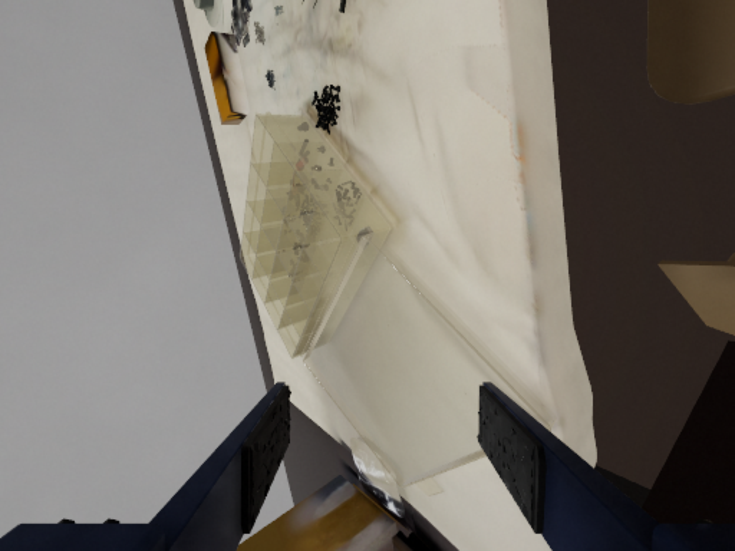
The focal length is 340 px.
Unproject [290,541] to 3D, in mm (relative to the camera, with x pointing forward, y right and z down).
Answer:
(429, -96, 333)

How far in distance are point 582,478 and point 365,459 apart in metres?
0.415

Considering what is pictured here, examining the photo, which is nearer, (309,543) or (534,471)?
(534,471)

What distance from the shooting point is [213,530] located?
0.257ft

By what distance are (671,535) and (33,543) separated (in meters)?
0.104

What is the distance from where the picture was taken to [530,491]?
9.8 cm

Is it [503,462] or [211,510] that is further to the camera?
[503,462]

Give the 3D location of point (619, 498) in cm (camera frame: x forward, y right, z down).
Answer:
(7.4, 5.4, 4.8)

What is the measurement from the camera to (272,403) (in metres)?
0.126

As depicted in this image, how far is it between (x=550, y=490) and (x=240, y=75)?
1.893 ft

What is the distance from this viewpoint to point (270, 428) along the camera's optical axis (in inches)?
4.58

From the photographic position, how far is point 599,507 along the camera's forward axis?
0.240 feet

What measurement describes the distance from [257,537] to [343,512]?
0.114m

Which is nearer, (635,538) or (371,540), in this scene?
(635,538)

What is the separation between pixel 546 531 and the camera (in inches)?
3.74

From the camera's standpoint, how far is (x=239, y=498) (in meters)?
0.094

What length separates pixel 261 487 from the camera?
0.107 meters
